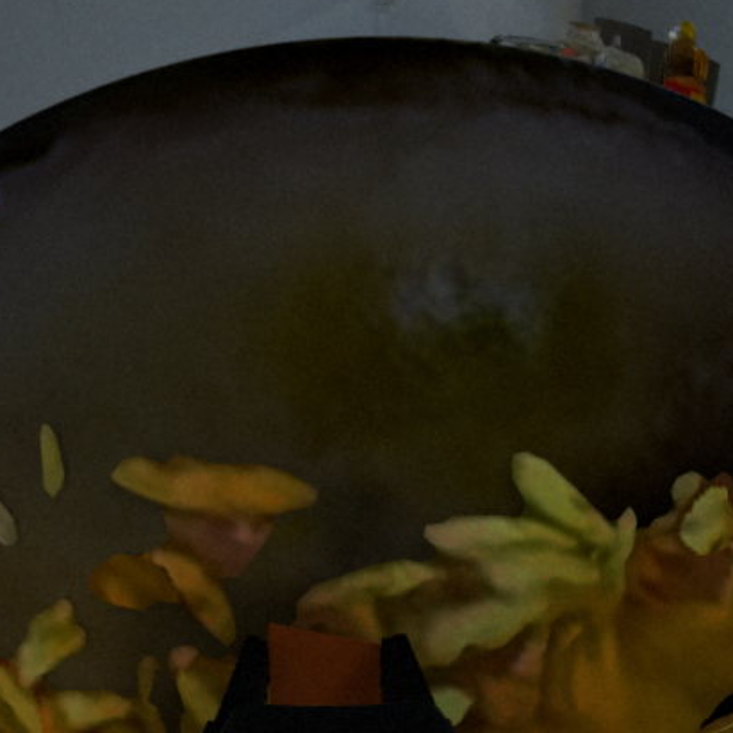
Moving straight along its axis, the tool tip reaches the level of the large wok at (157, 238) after 2 centimetres.
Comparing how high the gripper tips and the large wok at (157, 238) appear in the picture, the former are lower.
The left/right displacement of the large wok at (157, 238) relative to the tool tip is 5 centimetres left.
